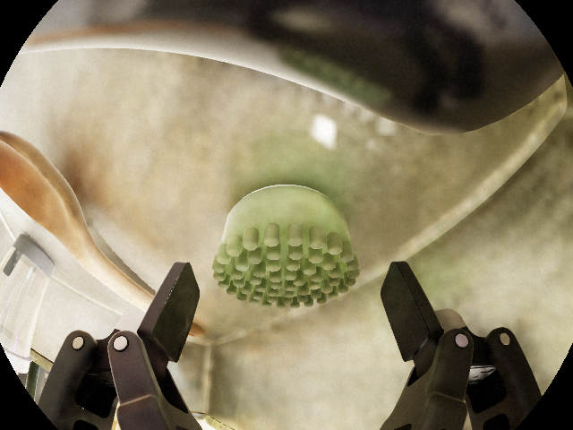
Operator: I want to know the distance between the gripper fingertips and the spot at pixel x=300, y=176.
A. 3.9cm
B. 1.2cm
C. 0.7cm
D. 2.2cm
Robot: A. 3.9cm
Operator: Would the gripper have to move left or right to meet the spot at pixel x=406, y=258?
A. right
B. left
Robot: A. right
Operator: what move, relative to the hand itself, reaches the spot at pixel x=430, y=169
A. left: 6.3cm, down: 4.5cm, forward: 0.5cm
B. left: 6.3cm, up: 4.5cm, forward: 0.5cm
C. right: 6.3cm, up: 4.5cm, forward: 0.5cm
D. right: 6.3cm, down: 4.5cm, forward: 0.5cm
Robot: C. right: 6.3cm, up: 4.5cm, forward: 0.5cm
Operator: From what the wrist cam shows, up or down to be dead-on the spot at pixel x=406, y=258?
A. down
B. up
Robot: A. down
Operator: How far in front of the end effector tip, along its axis, is the spot at pixel x=406, y=258?
Robot: 1.6cm
